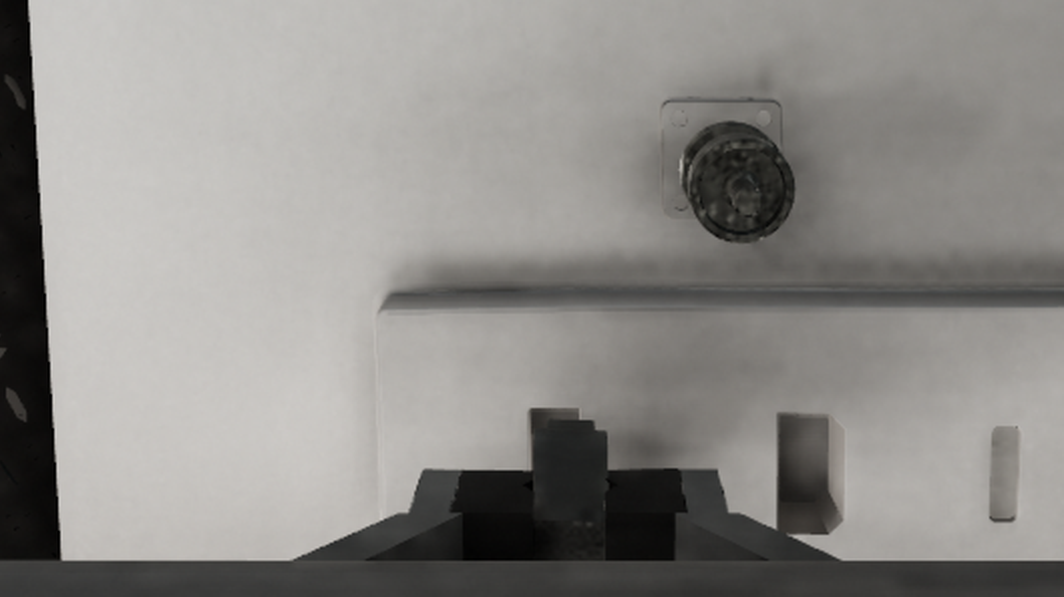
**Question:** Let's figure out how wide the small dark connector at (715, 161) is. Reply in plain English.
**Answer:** The small dark connector at (715, 161) measures 13 mm across.

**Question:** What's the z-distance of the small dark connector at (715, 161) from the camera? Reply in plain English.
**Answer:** From where the picture was taken, the small dark connector at (715, 161) is about 184 mm away.

